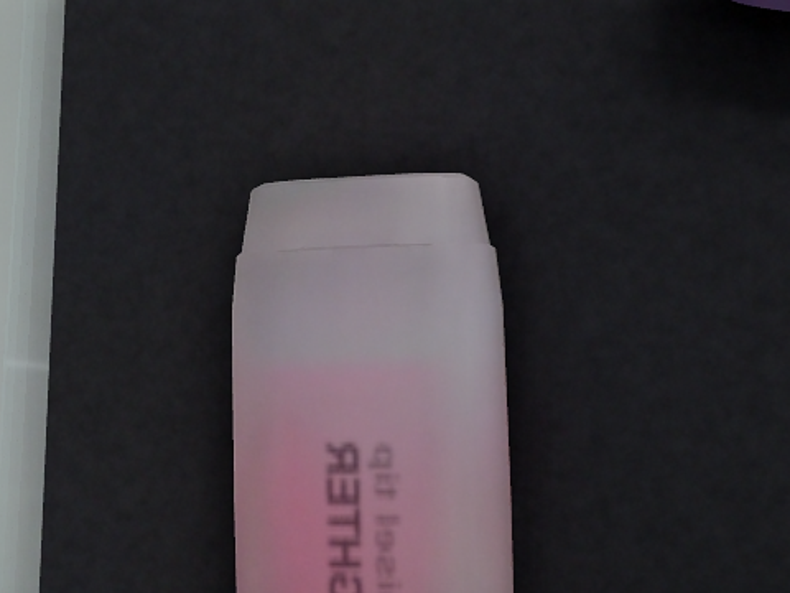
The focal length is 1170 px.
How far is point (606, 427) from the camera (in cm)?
10.7
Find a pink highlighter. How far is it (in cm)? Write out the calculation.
Location: (415, 379)
Edge pixels: (232, 386), (506, 382)
Apparent span = √((506 − 232)² + (386 − 382)²) = 274 px
Real span ≈ 2.4 cm
Depth = focal length × real span ÷ apparent span = 1170 × 2.4 ÷ 274 = 10.2 cm
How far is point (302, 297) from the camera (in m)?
0.100
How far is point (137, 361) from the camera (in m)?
0.117
